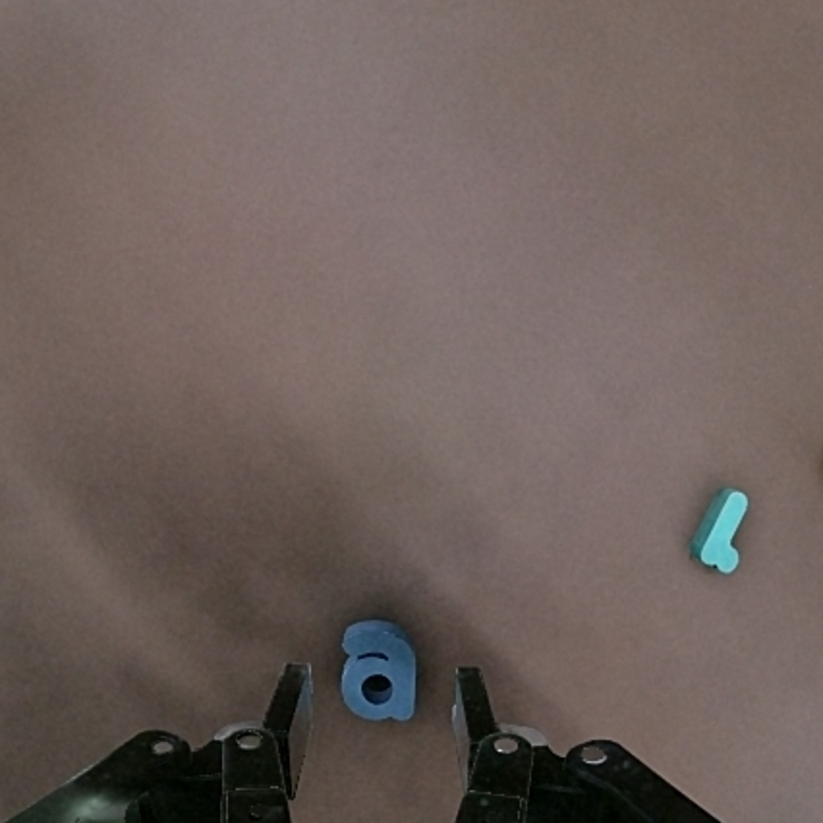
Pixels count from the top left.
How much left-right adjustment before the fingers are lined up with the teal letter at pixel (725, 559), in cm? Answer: right 11.1 cm
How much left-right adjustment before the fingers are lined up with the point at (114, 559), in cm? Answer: left 9.2 cm
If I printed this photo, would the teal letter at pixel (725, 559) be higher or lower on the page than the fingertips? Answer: higher
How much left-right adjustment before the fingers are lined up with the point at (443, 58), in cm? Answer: right 1.8 cm
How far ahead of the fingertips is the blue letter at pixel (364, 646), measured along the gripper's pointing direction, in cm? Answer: about 1.5 cm
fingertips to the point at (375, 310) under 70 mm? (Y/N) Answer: N
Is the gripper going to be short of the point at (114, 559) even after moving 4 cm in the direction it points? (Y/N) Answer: N
